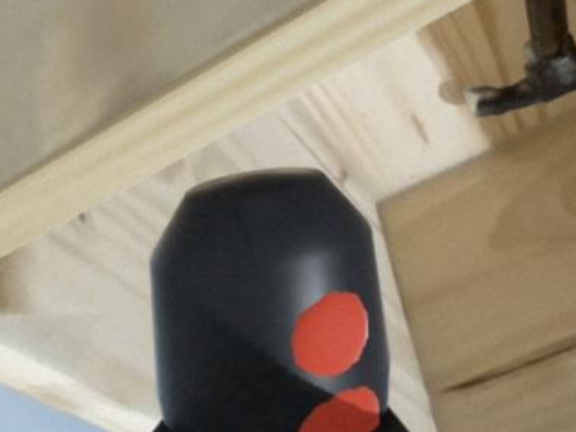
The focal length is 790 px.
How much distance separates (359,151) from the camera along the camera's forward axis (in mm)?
650

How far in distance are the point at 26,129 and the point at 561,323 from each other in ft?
1.515

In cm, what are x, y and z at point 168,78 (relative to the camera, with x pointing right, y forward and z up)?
(-2.5, 16.5, 2.9)

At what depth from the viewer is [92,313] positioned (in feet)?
0.889

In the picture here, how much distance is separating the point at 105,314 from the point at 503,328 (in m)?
0.378

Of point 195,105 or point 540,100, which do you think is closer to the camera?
point 195,105

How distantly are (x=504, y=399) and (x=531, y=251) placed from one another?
0.116 m

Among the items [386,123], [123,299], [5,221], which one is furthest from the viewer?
[386,123]

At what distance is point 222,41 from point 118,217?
0.538 feet

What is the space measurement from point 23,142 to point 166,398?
0.360ft

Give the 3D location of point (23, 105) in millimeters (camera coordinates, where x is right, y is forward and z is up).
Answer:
(-66, 194, 28)

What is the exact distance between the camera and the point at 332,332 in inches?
3.38

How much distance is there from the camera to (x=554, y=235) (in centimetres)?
59.7

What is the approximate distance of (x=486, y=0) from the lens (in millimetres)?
548

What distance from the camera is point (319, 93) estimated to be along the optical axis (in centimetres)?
59.4

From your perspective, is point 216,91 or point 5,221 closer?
point 216,91

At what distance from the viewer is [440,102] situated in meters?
0.618

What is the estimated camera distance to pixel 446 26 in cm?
56.0

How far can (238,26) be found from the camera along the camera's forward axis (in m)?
0.161

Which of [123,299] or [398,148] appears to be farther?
[398,148]

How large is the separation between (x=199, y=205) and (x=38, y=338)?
0.573ft

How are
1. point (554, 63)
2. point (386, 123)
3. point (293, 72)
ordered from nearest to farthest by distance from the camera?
point (293, 72), point (554, 63), point (386, 123)

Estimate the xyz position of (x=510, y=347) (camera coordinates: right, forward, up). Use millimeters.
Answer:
(159, 570, -94)
